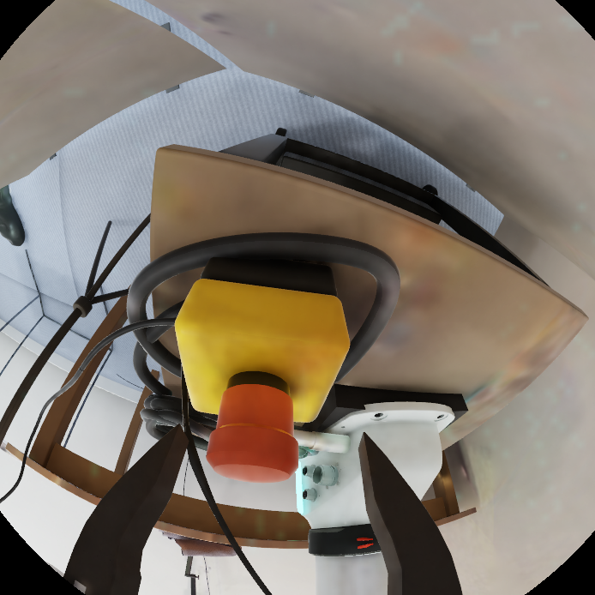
Looking through the camera, the point at 100,226 is about 723 mm away.
Between the emergency stop button near 248,340 and the point at 355,72, the greater distance from the camera belongs to the point at 355,72.
The camera sees the point at 461,461 at a depth of 618 mm.
The point at 503,307 lies at roughly 174 mm from the camera.
Looking through the camera, the point at 389,514 is about 64 mm away.
